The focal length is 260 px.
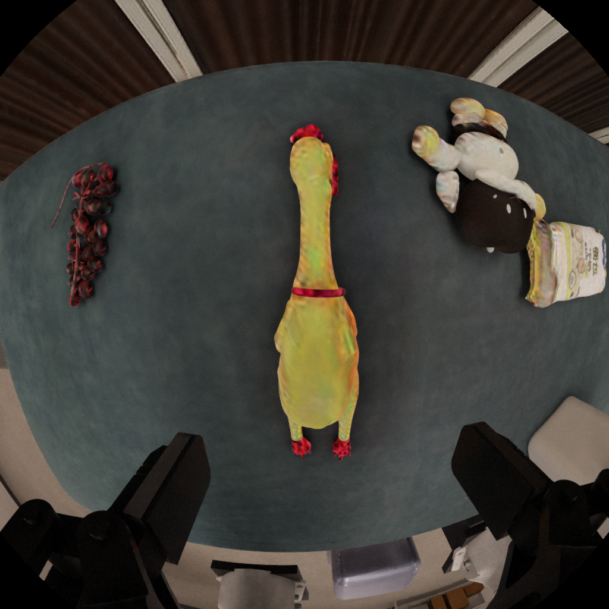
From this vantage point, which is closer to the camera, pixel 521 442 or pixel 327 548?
pixel 521 442

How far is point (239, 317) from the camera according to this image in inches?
9.52

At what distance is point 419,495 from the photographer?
0.928ft

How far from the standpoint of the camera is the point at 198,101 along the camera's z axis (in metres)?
0.207

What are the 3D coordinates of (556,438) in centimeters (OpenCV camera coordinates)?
(38.4, 20.3, 22.8)

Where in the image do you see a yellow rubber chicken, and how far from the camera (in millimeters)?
(308, 388), 181 millimeters

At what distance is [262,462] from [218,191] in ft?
0.982

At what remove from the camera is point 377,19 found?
0.677 feet

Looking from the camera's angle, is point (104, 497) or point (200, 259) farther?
point (104, 497)

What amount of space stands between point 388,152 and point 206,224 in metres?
0.190

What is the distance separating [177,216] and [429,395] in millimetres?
324

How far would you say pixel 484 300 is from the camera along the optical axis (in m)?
0.240

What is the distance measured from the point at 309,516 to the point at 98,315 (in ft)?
1.257

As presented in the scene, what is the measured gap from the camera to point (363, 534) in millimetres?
296

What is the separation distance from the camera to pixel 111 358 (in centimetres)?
25.0

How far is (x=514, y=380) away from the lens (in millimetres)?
256

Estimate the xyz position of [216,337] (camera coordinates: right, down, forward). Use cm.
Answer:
(-8.6, 3.2, 24.5)

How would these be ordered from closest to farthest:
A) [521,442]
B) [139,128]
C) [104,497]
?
[139,128] < [521,442] < [104,497]
